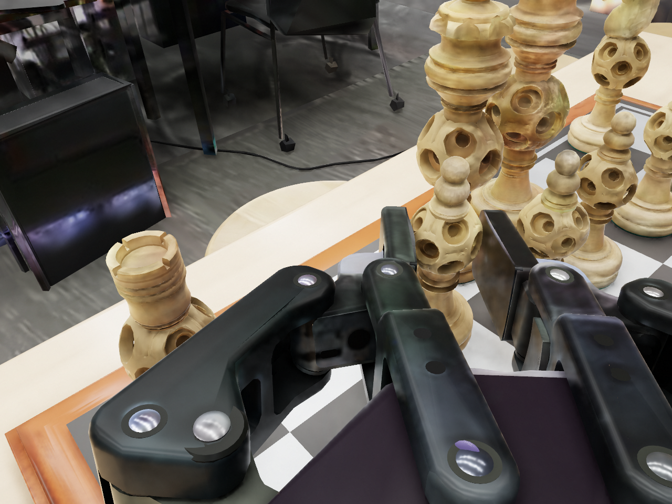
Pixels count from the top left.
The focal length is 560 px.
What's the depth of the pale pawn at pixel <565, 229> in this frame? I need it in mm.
About 169 mm from the camera.
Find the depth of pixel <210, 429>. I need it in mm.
About 80 mm.
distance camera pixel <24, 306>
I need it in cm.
About 169.4 cm from the camera.
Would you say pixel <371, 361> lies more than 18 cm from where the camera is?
nope
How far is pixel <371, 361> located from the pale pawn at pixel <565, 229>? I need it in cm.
Just about 8.1 cm.
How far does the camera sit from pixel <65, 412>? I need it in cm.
Looks like 18.8 cm.
